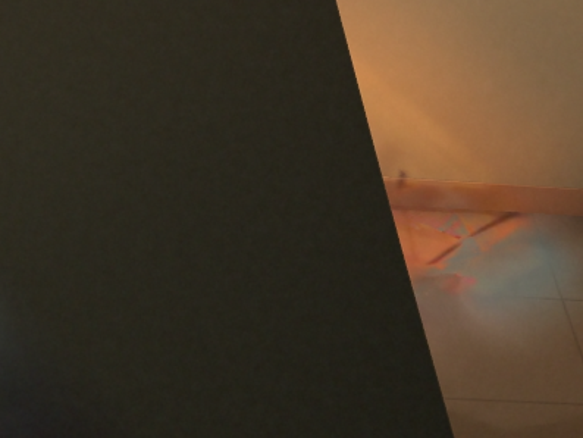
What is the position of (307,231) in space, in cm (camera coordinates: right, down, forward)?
(1.8, 1.4, 219.7)

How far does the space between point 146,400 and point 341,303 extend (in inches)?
11.01

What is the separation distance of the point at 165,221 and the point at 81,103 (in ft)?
0.810

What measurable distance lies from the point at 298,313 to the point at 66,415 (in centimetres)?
30.7

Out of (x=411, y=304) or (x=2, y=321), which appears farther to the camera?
(x=411, y=304)

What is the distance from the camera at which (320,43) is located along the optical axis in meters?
2.542

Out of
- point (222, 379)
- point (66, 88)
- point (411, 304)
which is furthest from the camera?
point (66, 88)

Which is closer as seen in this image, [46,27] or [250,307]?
[250,307]

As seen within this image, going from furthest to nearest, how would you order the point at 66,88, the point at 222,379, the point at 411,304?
the point at 66,88 > the point at 411,304 > the point at 222,379

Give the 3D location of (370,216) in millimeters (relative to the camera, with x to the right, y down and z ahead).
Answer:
(92, -3, 2239)

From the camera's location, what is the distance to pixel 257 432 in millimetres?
1910

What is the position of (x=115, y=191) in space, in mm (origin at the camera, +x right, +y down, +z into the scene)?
(-201, -31, 2202)

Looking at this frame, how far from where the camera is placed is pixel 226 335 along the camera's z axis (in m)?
2.024

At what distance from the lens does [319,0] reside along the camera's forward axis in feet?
8.640

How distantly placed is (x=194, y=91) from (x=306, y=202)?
249 millimetres

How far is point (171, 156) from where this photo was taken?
2.277 m

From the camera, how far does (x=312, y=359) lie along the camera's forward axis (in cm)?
201.4

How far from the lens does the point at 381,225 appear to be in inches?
87.71

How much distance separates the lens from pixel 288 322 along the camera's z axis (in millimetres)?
2058

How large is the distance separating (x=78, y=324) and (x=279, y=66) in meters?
0.600

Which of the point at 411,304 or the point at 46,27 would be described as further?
the point at 46,27

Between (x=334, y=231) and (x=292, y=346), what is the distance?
8.61 inches

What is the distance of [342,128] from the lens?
7.816 ft
